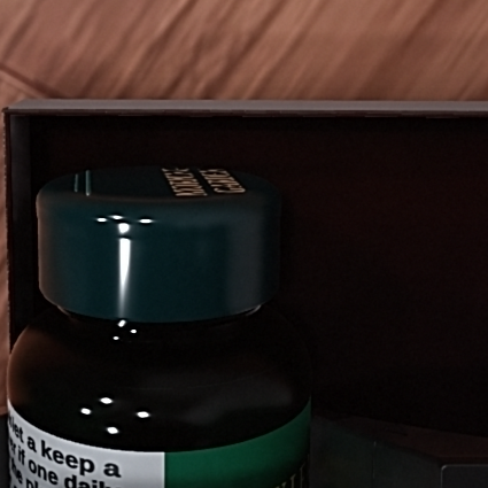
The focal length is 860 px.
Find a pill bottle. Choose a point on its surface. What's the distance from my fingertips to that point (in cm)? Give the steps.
Where the fingertips would meet: pixel (157, 426), depth ≈ 16.6 cm
Pill bottle: pixel (203, 395), depth ≈ 11.9 cm
Forward = object depth − fingertip depth = 11.9 − 16.6 = -4.7 cm
Right of the fingertips ≈ 0.7 cm
Down from the fingertips ≈ -1.9 cm
Straight-line distance = √(forward² + right² + down²) = √((-4.7)² + 0.7² + (-1.9)²) = 5.1 cm
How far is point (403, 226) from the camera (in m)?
0.165
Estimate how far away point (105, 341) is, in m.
0.127
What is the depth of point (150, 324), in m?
0.123
